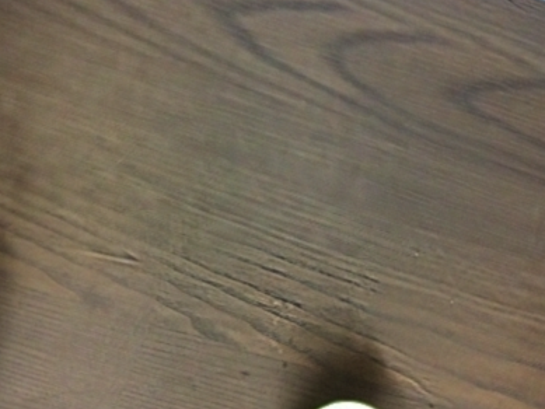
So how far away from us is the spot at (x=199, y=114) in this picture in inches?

roughly 31.1 inches

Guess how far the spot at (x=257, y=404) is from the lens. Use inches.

roughly 29.6 inches

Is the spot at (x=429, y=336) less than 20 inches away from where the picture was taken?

no

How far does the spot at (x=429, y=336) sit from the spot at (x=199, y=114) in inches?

roughly 9.6 inches

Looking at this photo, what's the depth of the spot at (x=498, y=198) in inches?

roughly 32.8 inches

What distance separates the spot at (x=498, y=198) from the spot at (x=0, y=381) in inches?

roughly 16.0 inches

